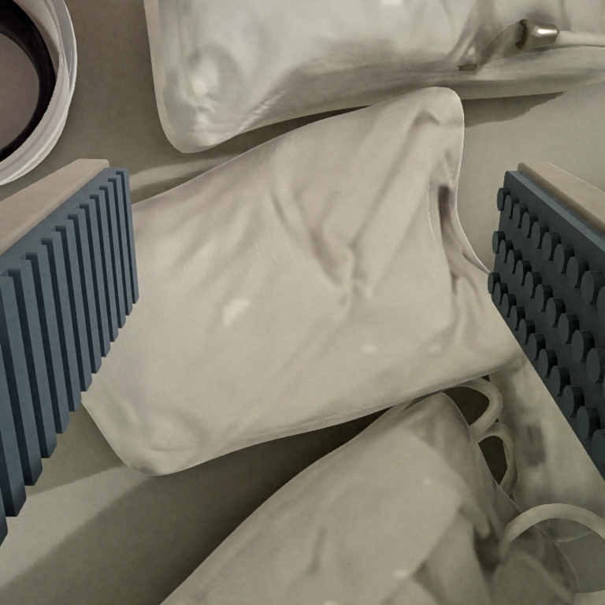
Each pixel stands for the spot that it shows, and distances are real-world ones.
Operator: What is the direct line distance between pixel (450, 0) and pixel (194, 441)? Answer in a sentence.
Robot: The actual distance between pixel (450, 0) and pixel (194, 441) is close to 154 millimetres.
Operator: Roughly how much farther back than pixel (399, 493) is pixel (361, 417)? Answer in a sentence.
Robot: The difference in camera distance, pixel (361, 417) minus pixel (399, 493), is 70 millimetres.
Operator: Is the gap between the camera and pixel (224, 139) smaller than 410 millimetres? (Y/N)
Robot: Y
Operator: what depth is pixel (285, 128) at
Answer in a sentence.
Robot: Pixel (285, 128) has a depth from the camera of 284 millimetres.
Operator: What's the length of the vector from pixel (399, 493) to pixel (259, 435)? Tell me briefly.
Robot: Straight-line distance, pixel (399, 493) to pixel (259, 435): 46 millimetres.
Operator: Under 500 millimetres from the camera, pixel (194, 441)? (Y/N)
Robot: Y
